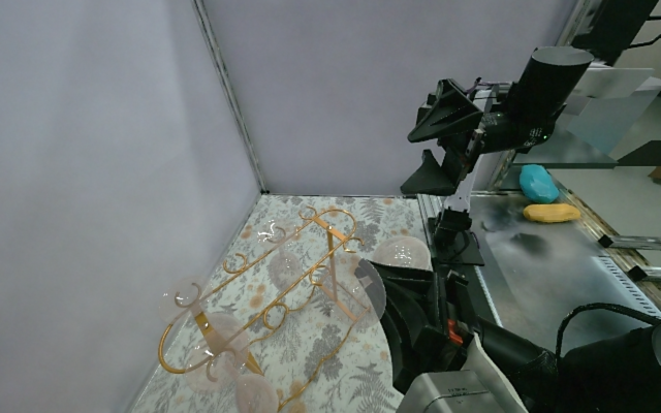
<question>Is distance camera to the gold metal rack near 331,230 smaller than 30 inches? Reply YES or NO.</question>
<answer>YES.</answer>
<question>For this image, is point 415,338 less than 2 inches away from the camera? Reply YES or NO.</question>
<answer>NO.</answer>
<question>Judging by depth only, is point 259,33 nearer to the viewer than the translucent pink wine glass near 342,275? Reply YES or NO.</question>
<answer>NO.</answer>
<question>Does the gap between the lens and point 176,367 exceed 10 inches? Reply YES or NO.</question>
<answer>YES.</answer>
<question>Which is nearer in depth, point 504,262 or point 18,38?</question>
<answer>Point 18,38.</answer>
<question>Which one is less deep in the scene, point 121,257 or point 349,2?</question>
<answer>Point 121,257.</answer>
